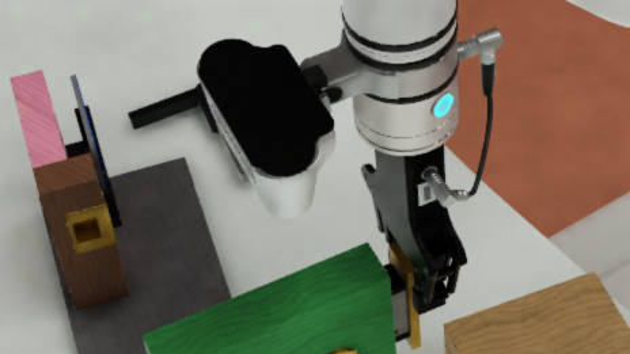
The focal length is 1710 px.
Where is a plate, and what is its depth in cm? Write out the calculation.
Location: (98, 168)
Edges: (72, 74), (104, 189)
Size in the image = sqrt((104 - 72)**2 + (189 - 74)**2) = 119 px
Real size ~ 7.9 cm
Distance = focal length * real size / size in the image = 1710 * 7.9 / 119 = 113.5 cm
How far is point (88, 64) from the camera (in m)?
1.312
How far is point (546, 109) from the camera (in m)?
2.247
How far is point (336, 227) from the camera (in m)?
1.185
